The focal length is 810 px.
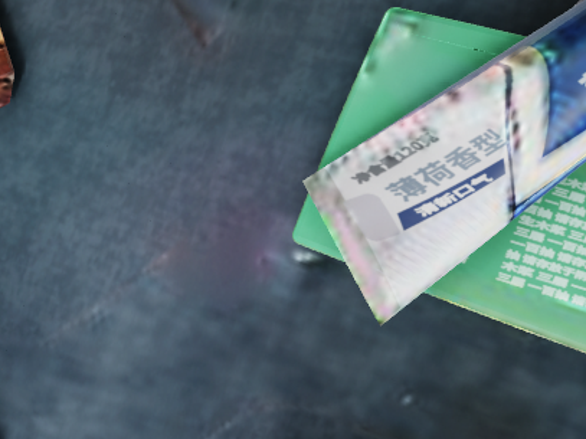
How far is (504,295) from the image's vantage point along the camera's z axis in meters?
0.283

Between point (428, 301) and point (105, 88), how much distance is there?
0.597ft

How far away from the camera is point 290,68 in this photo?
36.6cm

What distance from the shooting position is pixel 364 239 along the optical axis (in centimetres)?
28.3

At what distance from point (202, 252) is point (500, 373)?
14.0 centimetres

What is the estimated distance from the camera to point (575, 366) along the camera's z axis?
333mm

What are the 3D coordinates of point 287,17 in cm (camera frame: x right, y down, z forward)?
(-0.3, -9.1, 36.7)

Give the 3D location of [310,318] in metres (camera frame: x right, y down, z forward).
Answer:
(0.008, 0.044, 0.358)

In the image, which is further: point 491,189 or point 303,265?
point 303,265

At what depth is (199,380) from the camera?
1.209ft

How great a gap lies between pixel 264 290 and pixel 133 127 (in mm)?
100

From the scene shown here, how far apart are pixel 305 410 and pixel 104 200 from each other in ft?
0.450

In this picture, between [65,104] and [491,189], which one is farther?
[65,104]

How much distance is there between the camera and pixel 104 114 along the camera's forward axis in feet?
1.267

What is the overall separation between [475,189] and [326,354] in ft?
0.400

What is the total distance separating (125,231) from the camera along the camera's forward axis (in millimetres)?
380

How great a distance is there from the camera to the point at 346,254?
0.938ft

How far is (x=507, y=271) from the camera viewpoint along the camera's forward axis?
28.3 cm

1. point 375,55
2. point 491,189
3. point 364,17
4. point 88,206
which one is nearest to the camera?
point 491,189

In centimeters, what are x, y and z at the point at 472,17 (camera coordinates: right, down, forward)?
(7.6, -8.6, 34.9)

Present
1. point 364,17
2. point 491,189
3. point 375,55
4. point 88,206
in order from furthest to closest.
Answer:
point 88,206 > point 364,17 > point 375,55 > point 491,189

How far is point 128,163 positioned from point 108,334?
82mm
